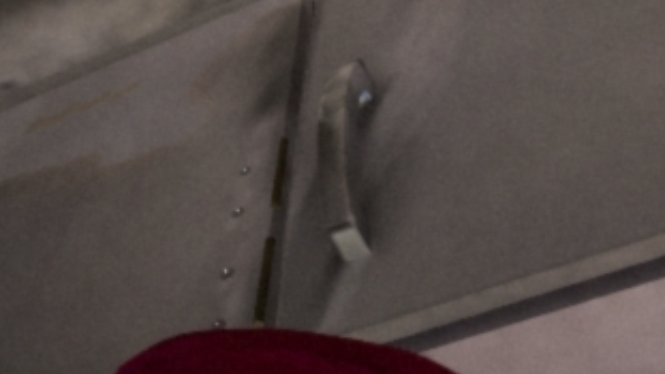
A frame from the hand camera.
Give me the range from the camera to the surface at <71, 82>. approx. 0.718 m
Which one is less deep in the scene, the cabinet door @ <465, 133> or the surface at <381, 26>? the cabinet door @ <465, 133>
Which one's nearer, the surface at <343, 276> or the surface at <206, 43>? the surface at <343, 276>
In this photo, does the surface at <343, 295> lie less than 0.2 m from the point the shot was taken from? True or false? false
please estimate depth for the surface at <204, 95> approx. 0.617 m
